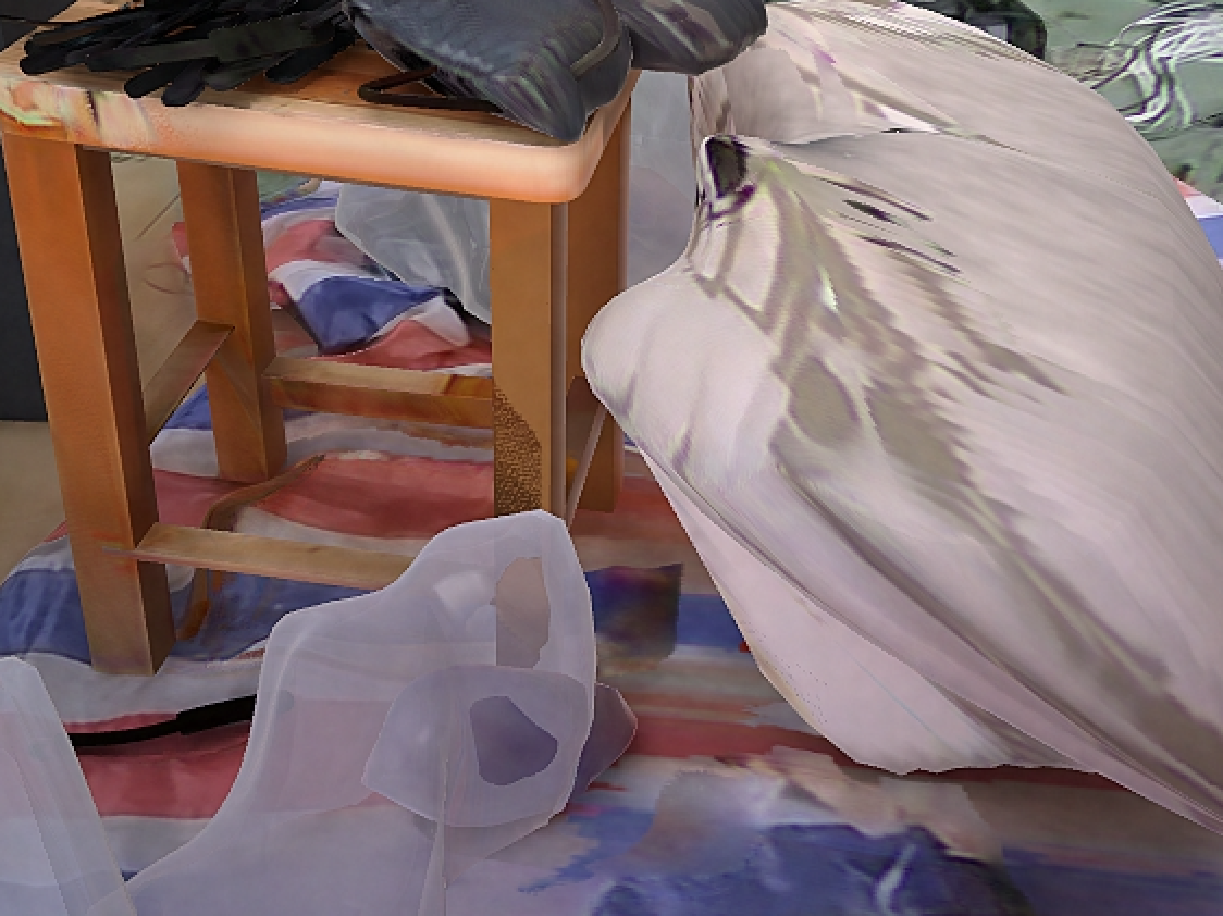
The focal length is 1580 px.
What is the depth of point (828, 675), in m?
0.900
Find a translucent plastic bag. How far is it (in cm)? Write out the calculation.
Location: (401, 684)
Opposite edges: (294, 611), (446, 898)
Size in pixels = √((446 - 294)² + (898 - 611)²) = 325 px
True size ≈ 16.4 cm
Distance from the camera = focal length × true size / size in pixels = 1580 × 16.4 / 325 = 79.7 cm
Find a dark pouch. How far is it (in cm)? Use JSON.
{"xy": [458, 29], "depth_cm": 77.7}
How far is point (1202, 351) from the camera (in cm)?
82.7
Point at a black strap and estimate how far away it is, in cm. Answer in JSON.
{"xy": [229, 710], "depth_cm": 93.2}
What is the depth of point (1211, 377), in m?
0.822
